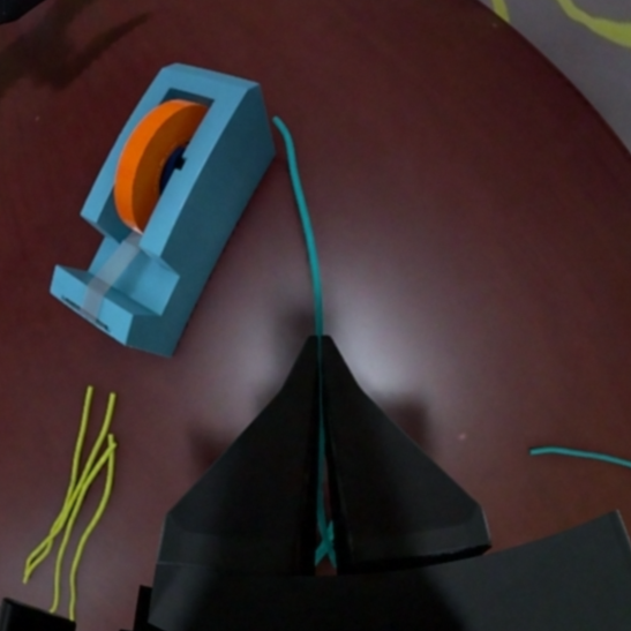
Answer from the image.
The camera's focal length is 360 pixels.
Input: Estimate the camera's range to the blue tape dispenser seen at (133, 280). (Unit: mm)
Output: about 134 millimeters
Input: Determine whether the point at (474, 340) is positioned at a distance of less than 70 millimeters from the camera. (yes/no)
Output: no
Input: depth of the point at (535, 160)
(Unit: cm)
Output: about 17.0 centimeters
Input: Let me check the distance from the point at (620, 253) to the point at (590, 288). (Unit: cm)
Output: about 3.9 centimeters
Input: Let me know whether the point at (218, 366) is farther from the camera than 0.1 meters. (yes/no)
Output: yes
